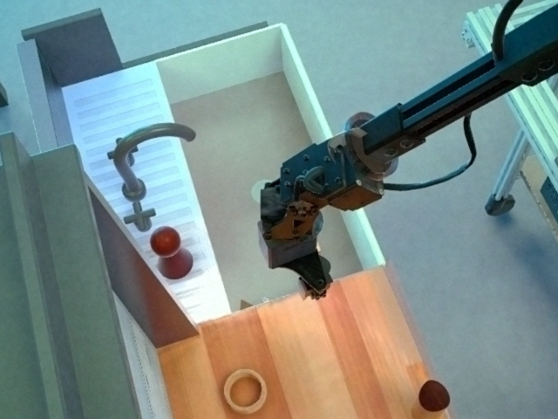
Input: What is the distance between the camera and the wooden ring at <239, 373>? Answer in a sentence.
Output: I'd say 723 mm.
Input: Estimate depth: the point at <188, 401>. Tell me briefly.
Output: 729 mm.
Input: Of the two, the point at <537, 353> and the point at <170, 56>, which one is farther back? Tell me briefly.
Output: Probably the point at <537, 353>.
Input: Farther one, the point at <449, 205> or the point at <409, 145>? Answer in a sentence.
Output: The point at <449, 205> sits farther back.
Input: Along the viewing direction, how far away is the point at <438, 196>? Answer in a sentence.
Output: The point at <438, 196> sits about 1409 mm away.
